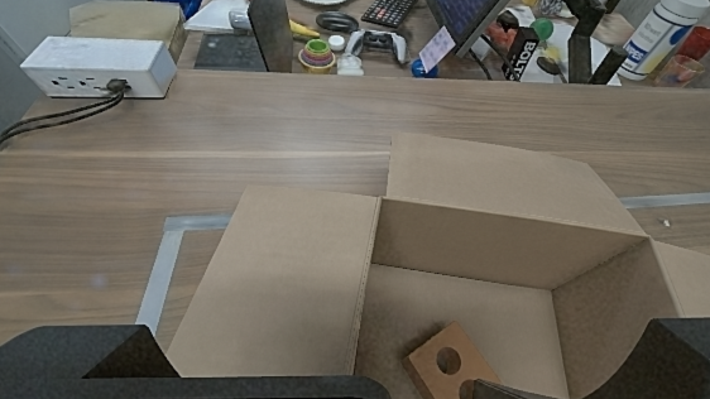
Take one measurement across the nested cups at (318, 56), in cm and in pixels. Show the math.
Physical span: about 8.4 cm
Endpoints: (298, 56), (334, 56)
Span in pixels = 334 - 298 = 36 px
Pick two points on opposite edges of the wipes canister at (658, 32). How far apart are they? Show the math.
Physical span: about 11.0 cm
Endpoints: (643, 20), (674, 46)
Span in pixels = sqrt((674 - 643)^2 + (46 - 20)^2) = 40 px
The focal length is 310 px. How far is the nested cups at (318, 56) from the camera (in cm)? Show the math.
Depth = focal length * physical span / span in pixels = 310 * 8.4 / 36 = 72.3 cm
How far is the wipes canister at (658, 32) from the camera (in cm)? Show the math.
Depth = focal length * physical span / span in pixels = 310 * 11.0 / 40 = 85.2 cm
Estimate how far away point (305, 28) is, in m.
0.839
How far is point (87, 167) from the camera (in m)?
0.362
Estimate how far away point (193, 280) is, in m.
0.308
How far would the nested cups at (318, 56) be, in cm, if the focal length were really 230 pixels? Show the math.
Depth = focal length * physical span / span in pixels = 230 * 8.4 / 36 = 53.7 cm
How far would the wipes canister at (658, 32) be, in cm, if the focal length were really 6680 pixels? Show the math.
Depth = focal length * physical span / span in pixels = 6680 * 11.0 / 40 = 1837.0 cm
